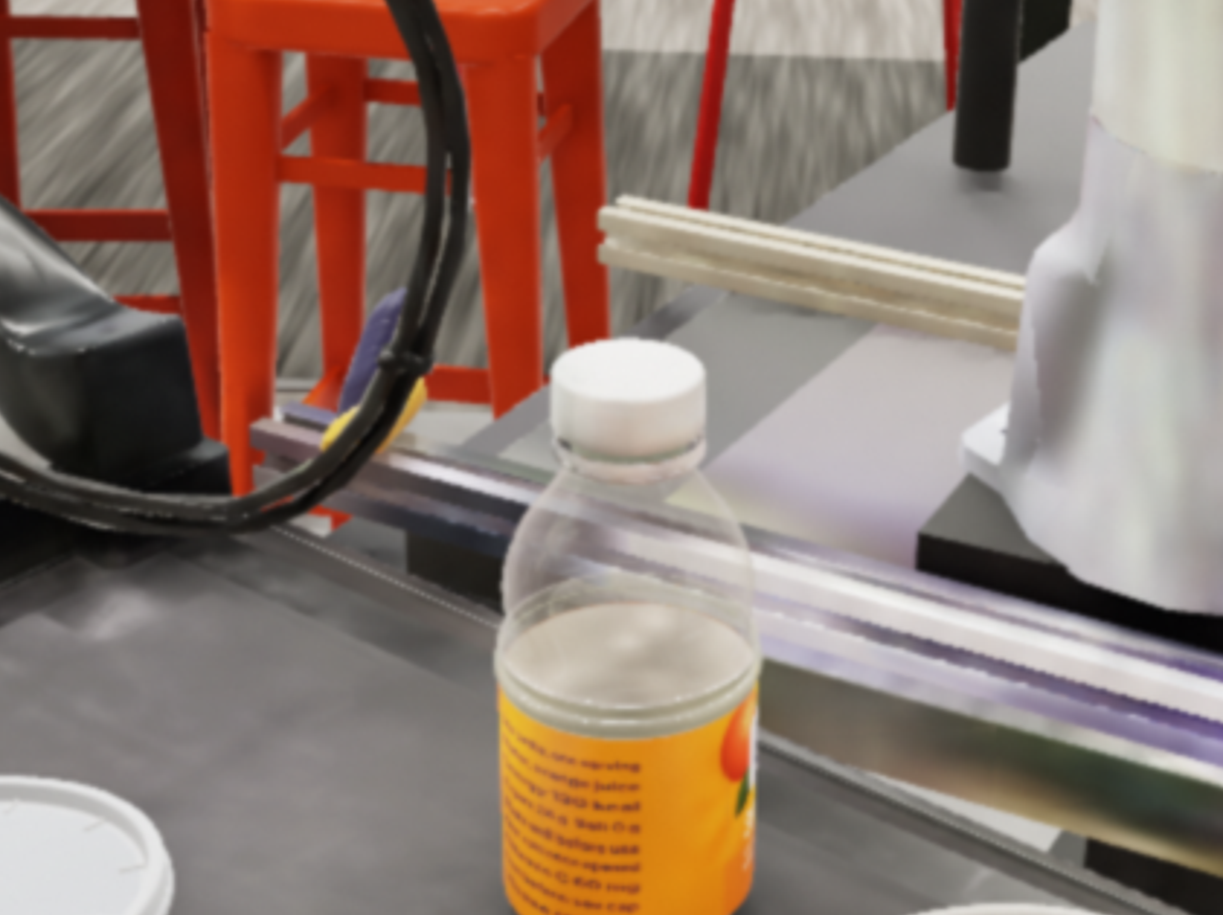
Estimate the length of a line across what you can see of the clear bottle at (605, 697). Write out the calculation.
Real span ≈ 6.0 cm
Edge pixels: (499, 697), (758, 697)
Apparent span = 758 − 499 = 259 px
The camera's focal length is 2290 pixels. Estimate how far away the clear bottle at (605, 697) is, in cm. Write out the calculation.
Depth = focal length × real span ÷ apparent span = 2290 × 6.0 ÷ 259 = 53.1 cm
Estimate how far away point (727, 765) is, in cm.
53.9
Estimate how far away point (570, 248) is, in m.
2.187
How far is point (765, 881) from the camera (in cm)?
58.8
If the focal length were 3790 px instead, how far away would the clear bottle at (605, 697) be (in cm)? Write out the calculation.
Depth = focal length × real span ÷ apparent span = 3790 × 6.0 ÷ 259 = 87.8 cm
